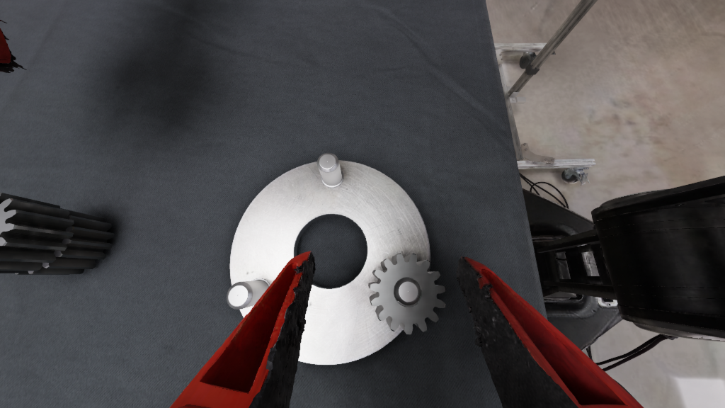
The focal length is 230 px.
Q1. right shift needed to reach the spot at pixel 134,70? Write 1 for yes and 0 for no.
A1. 0

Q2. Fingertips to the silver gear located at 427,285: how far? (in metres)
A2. about 0.039 metres

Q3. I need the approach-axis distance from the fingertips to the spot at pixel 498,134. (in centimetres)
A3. about 12.2 centimetres

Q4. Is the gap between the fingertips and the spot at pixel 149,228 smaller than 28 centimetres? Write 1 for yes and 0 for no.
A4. 1

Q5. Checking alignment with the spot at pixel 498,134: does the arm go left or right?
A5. right

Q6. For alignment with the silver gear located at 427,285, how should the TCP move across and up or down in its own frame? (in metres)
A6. right 0.024 metres; down 0.025 metres

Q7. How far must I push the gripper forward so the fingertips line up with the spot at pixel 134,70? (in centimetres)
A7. about 15.5 centimetres

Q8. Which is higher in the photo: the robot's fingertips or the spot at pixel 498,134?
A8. the spot at pixel 498,134

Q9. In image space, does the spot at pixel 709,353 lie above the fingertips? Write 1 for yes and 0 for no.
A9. 0

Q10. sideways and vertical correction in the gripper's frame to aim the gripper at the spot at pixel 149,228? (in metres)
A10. left 0.171 metres; down 0.017 metres

